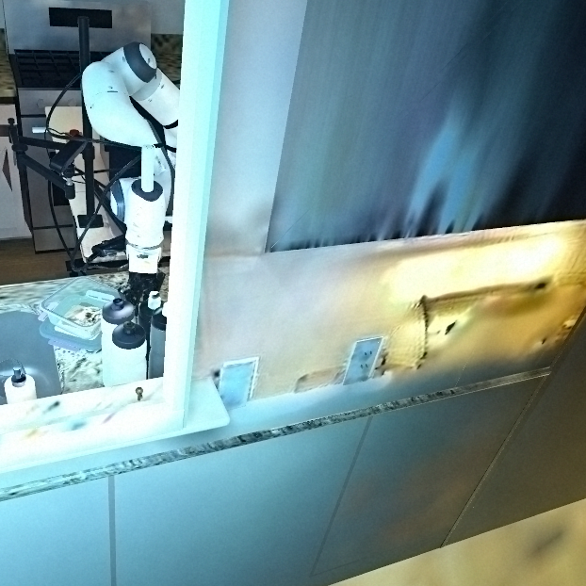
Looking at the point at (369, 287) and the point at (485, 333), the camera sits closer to the point at (369, 287).
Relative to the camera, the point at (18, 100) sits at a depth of 2.7 m.
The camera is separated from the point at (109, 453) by 1.1 m.
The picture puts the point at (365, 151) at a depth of 0.9 m.
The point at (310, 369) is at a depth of 1.2 m.
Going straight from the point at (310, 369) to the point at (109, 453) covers 0.4 m.
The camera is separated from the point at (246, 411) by 1.2 m.
